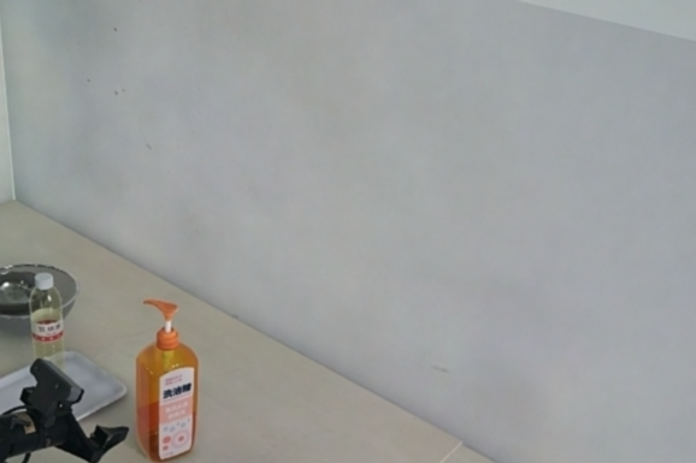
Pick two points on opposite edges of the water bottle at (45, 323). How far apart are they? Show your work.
Actual size ≈ 5.4 cm
Edge pixels: (31, 324), (62, 322)
Size in the image = √((62 - 31)² + (324 - 322)²) = 31 px
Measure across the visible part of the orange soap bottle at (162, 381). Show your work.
Actual size ≈ 9.9 cm
Edge pixels: (136, 381), (197, 381)
Size in the image = 197 - 136 = 61 px
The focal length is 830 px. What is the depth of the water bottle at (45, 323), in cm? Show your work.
Distance from the camera = focal length · actual size / size in the image = 830 · 5.4 / 31 = 144.6 cm
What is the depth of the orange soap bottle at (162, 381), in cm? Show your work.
Distance from the camera = focal length · actual size / size in the image = 830 · 9.9 / 61 = 134.7 cm
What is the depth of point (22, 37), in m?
1.985
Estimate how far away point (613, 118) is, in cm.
117.6
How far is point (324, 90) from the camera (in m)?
1.478
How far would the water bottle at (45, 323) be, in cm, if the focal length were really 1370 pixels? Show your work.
Distance from the camera = focal length · actual size / size in the image = 1370 · 5.4 / 31 = 238.6 cm
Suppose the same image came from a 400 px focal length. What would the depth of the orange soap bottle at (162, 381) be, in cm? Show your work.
Distance from the camera = focal length · actual size / size in the image = 400 · 9.9 / 61 = 64.9 cm
